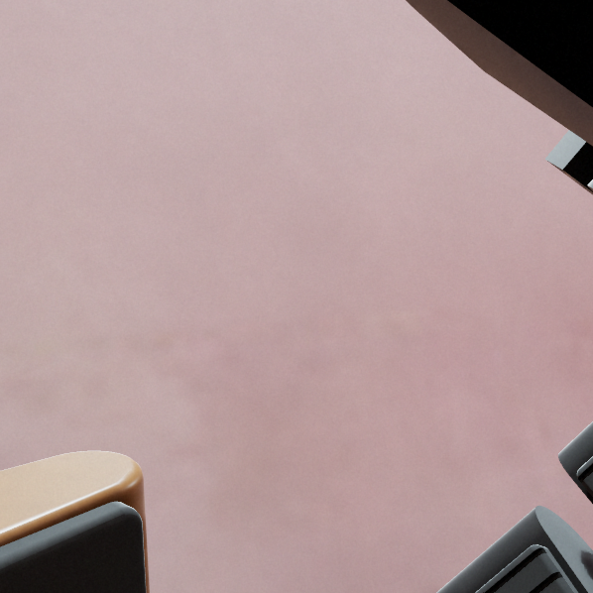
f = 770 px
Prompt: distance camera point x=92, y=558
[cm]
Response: 8.4 centimetres.

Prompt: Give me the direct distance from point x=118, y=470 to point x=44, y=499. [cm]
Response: 1.1 centimetres.

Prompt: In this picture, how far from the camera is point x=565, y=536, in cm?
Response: 10.4 centimetres.

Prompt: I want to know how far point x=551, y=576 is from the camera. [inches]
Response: 3.8 inches.

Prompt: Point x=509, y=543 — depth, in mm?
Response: 104 millimetres.

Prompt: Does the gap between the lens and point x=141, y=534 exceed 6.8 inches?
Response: No.

